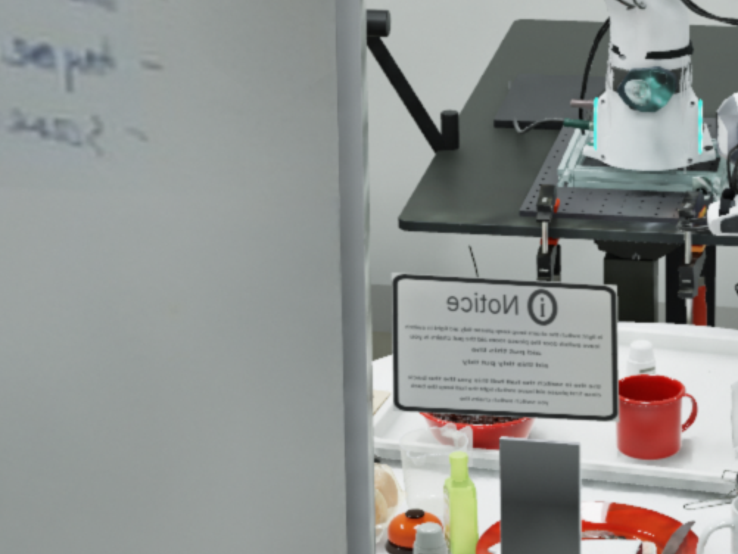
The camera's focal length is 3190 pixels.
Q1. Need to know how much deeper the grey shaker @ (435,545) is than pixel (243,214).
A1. Approx. 87 centimetres.

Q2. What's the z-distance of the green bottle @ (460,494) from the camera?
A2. Approx. 364 centimetres.

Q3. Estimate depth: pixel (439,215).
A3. Approx. 444 centimetres.

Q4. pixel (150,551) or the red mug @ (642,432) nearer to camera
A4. Pixel (150,551).

